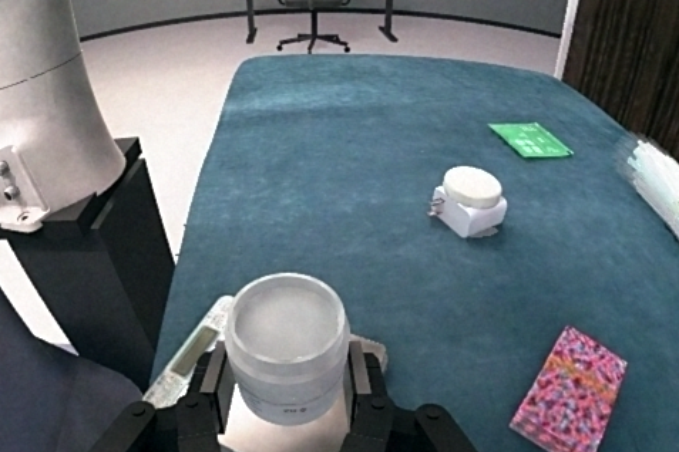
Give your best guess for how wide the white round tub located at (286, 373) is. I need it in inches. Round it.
2 inches.
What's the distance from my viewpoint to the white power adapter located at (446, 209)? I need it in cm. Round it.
36 centimetres.
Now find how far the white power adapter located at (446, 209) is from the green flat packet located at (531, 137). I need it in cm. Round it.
27 centimetres.
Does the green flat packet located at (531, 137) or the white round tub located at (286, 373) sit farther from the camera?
The green flat packet.
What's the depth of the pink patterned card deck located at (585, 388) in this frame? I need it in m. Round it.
0.23 metres.
